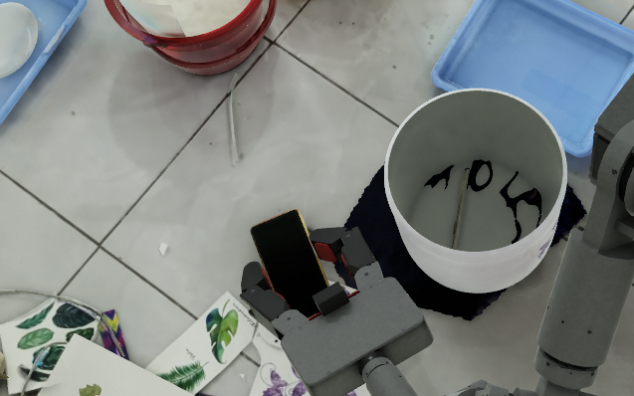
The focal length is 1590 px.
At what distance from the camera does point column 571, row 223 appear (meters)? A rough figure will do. 2.3 meters.
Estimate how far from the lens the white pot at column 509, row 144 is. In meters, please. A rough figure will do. Approximately 2.3 meters.
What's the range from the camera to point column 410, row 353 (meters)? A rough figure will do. Point column 410, row 353 sits about 2.0 meters away.
